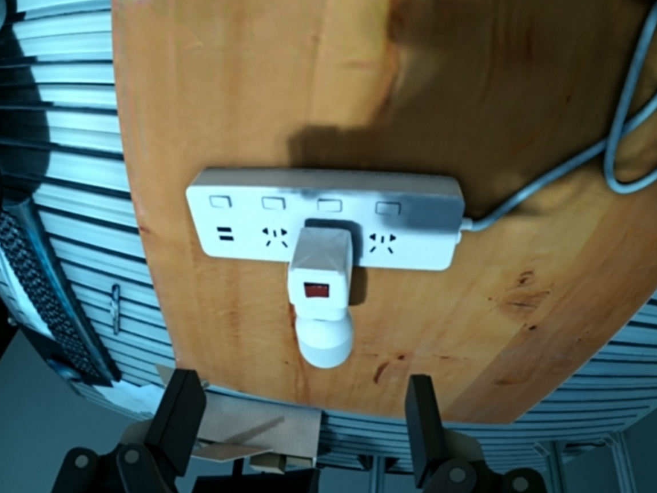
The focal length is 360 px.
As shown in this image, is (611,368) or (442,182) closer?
(442,182)

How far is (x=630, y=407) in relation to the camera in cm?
54.7

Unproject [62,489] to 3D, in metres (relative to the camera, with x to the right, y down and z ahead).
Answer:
(-0.081, 0.073, 0.070)

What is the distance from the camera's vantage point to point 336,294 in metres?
0.23

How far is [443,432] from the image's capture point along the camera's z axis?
98mm

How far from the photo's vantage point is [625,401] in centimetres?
51.5

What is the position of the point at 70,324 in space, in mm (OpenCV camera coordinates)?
(-422, 127, 476)

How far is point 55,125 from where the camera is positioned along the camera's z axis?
26.7cm

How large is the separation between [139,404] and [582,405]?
956 mm

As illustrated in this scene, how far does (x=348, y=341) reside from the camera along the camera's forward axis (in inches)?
11.37

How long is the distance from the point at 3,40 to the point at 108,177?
0.620 feet

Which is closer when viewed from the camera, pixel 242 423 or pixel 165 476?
pixel 165 476

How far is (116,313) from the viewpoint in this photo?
44.8cm

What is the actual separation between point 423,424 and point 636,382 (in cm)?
67.9

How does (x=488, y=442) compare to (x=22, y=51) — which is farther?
(x=488, y=442)

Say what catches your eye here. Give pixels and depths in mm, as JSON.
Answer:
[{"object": "white bulb holder", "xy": [327, 281], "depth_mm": 227}, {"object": "cardboard box", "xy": [263, 433], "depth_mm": 534}, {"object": "white power strip", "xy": [226, 214], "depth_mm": 273}, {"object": "keyboard", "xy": [44, 278], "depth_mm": 409}]

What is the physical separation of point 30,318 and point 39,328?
0.03 metres

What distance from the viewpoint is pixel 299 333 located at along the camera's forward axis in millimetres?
283
